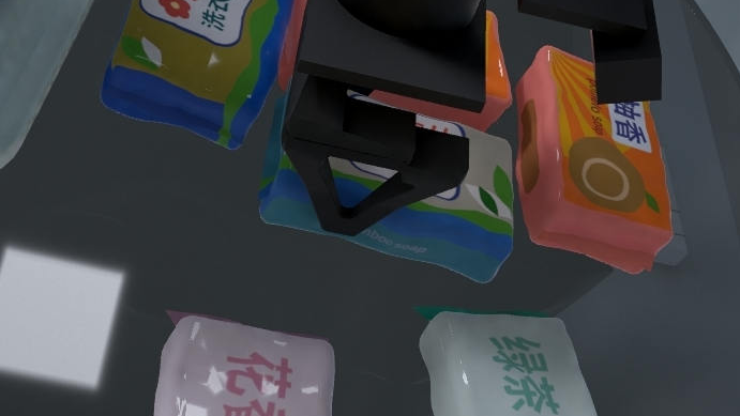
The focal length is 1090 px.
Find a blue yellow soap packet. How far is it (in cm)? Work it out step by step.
Position in the image: (229, 24)
Endpoints: (130, 2), (279, 61)
Apparent size = √((279 − 130)² + (61 − 2)²) = 160 px
Actual size ≈ 6.8 cm
Distance = focal length × actual size ÷ apparent size = 1090 × 6.8 ÷ 160 = 46.3 cm
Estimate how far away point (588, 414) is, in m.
0.429
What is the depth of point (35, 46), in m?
0.472
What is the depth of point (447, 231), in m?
0.458
